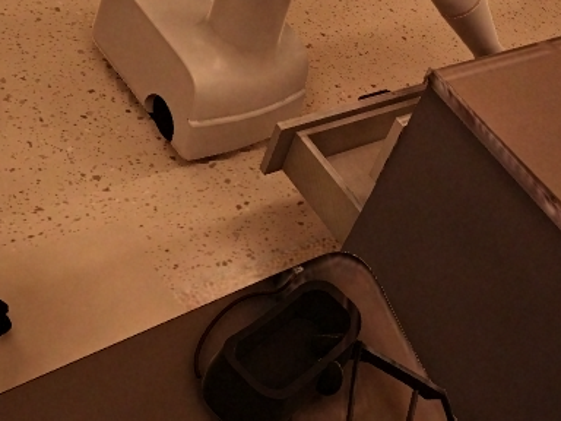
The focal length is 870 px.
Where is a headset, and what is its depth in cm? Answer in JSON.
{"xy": [291, 374], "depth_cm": 94.8}
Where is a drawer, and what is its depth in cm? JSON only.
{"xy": [396, 132], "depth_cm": 142.4}
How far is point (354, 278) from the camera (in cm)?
111.3
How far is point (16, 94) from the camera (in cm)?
216.7
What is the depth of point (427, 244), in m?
1.453
